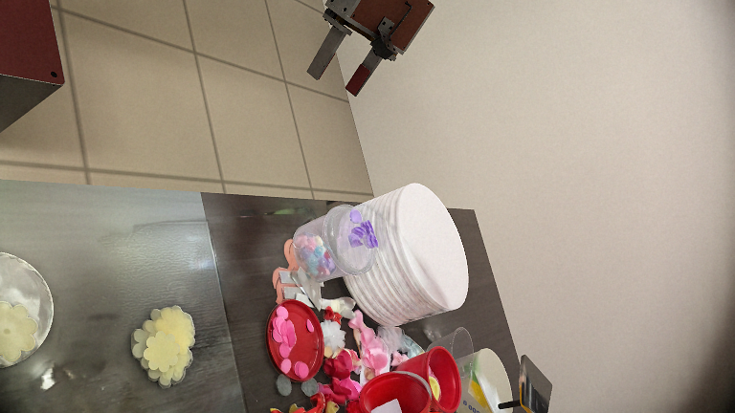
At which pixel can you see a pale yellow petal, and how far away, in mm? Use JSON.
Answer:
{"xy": [162, 347], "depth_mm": 575}

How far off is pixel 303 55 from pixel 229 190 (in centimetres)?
88.1

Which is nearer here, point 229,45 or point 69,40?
point 69,40

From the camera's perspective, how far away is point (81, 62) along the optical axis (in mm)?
1534

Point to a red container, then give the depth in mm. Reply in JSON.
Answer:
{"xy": [400, 400], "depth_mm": 865}

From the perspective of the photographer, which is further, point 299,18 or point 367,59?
point 299,18

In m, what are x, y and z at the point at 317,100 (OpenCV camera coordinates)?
(-0.211, -0.443, 2.446)

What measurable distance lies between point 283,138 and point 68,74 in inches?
32.24

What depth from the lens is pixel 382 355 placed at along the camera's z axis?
2.873 feet

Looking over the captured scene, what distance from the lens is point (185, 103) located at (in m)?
1.80

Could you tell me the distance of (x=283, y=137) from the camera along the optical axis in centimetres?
216.8

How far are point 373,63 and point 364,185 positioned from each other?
5.559ft

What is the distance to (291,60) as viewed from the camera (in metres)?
2.38

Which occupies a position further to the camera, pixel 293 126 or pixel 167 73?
pixel 293 126

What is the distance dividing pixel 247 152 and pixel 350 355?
1275 millimetres

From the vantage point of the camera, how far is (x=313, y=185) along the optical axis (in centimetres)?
222.6

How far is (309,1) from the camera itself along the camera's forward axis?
2.67 metres

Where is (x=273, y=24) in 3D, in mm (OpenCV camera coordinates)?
(-380, -736, 2354)

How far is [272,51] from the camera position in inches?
90.03
